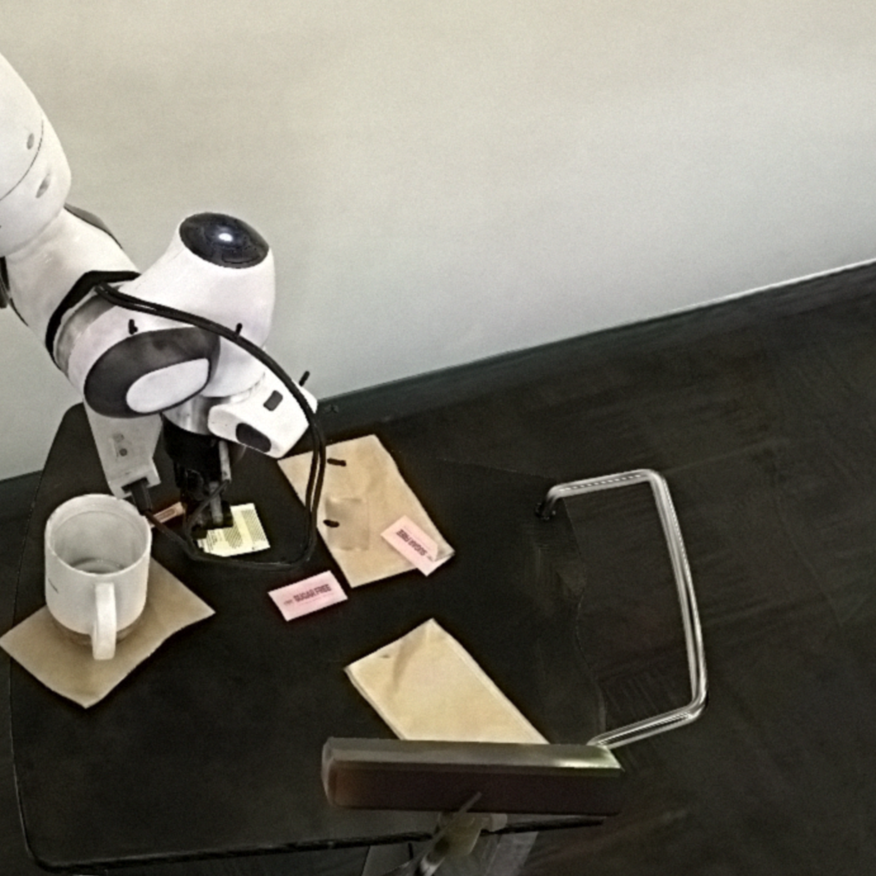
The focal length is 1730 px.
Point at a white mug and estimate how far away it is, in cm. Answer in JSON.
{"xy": [98, 616], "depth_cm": 139.9}
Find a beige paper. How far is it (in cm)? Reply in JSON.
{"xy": [365, 497], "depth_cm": 164.3}
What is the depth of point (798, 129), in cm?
291.8
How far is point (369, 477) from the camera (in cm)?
165.9
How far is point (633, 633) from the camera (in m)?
2.84
